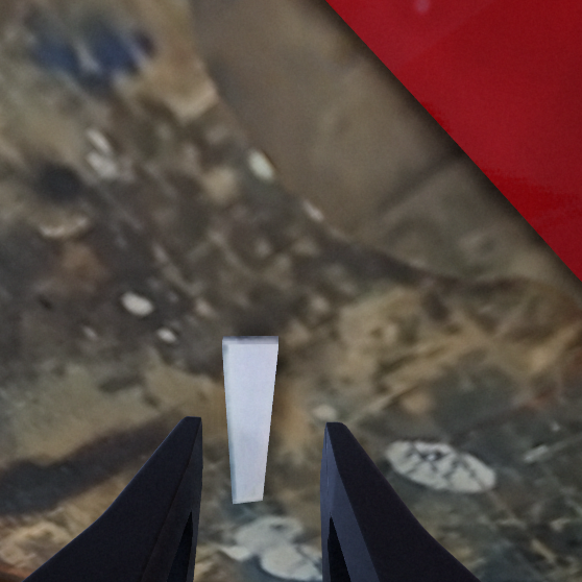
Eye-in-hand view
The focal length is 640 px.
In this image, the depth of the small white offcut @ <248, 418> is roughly 4.5 inches.
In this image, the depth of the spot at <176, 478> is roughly 3.3 inches.
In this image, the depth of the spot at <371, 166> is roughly 3.7 inches.
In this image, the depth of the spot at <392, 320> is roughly 4.2 inches.
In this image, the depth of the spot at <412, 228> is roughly 3.9 inches.
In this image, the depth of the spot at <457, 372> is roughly 4.4 inches.
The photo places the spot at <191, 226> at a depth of 3.8 inches.
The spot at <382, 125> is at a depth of 3.5 inches.
